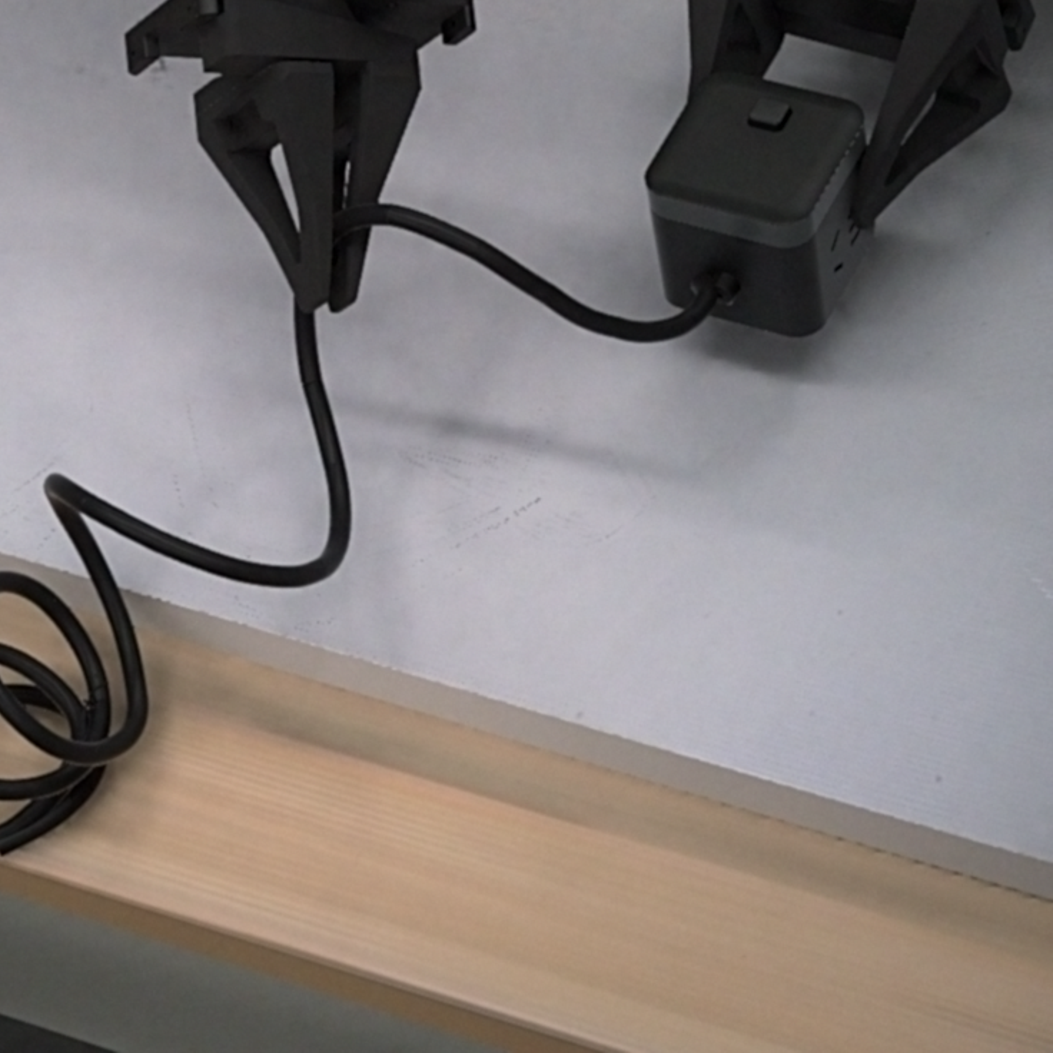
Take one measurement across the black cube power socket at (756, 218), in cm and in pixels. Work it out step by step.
Actual size ≈ 8.2 cm
Opposite edges: (730, 321), (790, 84)
Size in pixels = sqrt((790 - 730)^2 + (321 - 84)^2) = 244 px
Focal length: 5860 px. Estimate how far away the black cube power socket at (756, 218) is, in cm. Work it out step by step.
Depth = focal length * actual size / size in pixels = 5860 * 8.2 / 244 = 196.9 cm
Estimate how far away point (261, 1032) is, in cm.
224.8
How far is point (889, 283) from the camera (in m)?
2.004
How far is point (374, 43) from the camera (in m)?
1.914
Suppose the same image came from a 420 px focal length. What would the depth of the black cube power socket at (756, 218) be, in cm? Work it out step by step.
Depth = focal length * actual size / size in pixels = 420 * 8.2 / 244 = 14.1 cm
